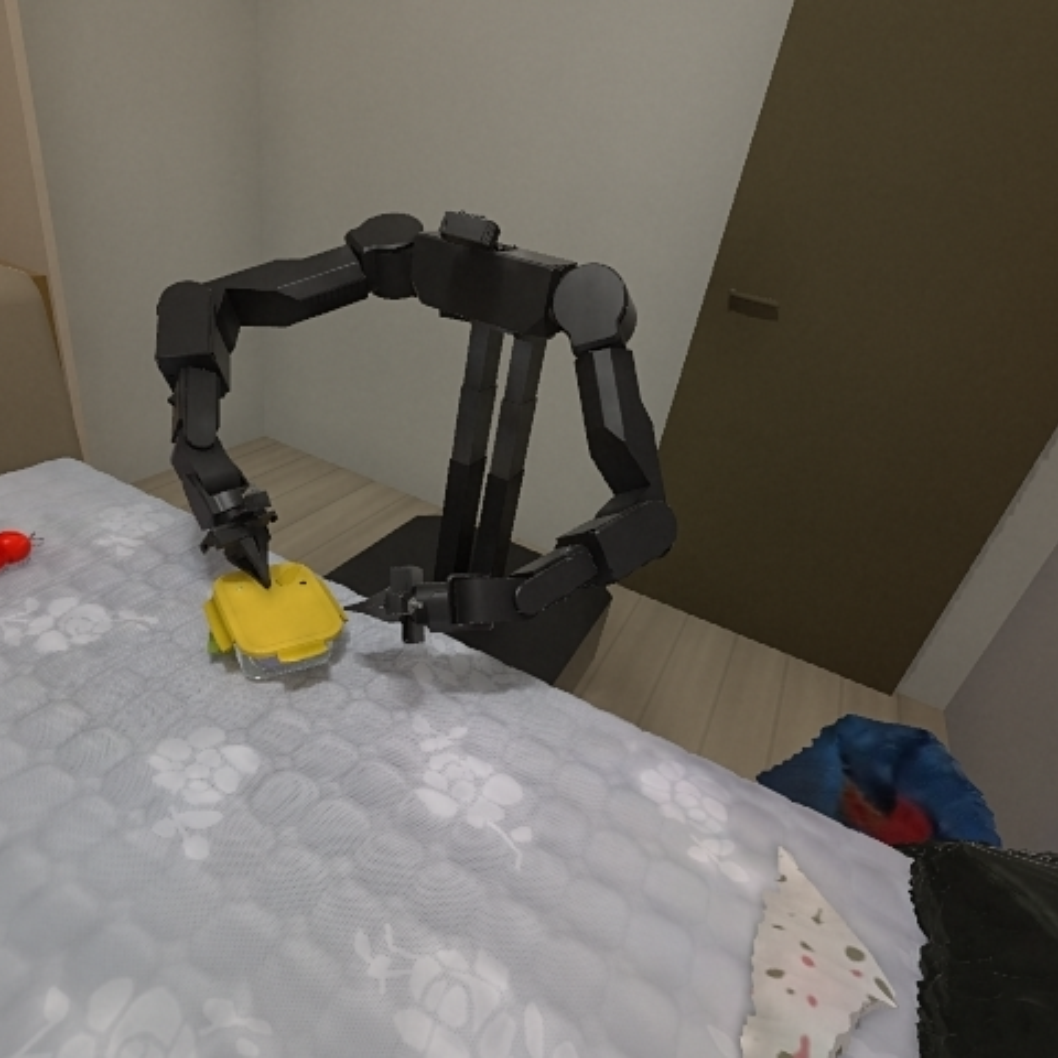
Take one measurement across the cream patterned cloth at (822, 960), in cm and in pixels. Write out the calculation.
True span ≈ 13.2 cm
Edges: (753, 951), (879, 968)
Span in the image = sqrt((879 - 753)^2 + (968 - 951)^2) = 127 px
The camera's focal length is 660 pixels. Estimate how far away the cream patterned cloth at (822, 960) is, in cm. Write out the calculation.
Depth = focal length * true span / span in the image = 660 * 13.2 / 127 = 68.6 cm
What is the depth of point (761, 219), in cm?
163.4
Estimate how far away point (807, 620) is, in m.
1.972
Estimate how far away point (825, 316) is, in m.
1.652
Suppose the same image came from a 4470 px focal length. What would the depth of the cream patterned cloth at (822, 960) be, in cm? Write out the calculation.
Depth = focal length * true span / span in the image = 4470 * 13.2 / 127 = 464.6 cm
